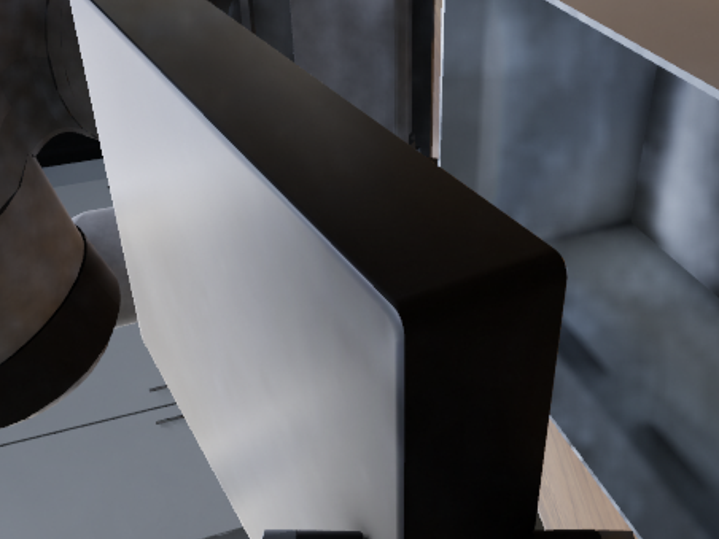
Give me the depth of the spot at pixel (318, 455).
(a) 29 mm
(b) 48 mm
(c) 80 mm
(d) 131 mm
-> d
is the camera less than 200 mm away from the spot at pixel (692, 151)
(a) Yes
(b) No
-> b
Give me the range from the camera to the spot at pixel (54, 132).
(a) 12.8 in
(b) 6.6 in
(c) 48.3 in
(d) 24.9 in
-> a
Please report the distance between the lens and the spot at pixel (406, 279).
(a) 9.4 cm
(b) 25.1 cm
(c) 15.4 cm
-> a
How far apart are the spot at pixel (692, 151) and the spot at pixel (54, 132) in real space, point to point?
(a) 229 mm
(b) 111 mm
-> a
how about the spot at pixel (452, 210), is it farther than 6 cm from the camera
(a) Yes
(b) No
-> a
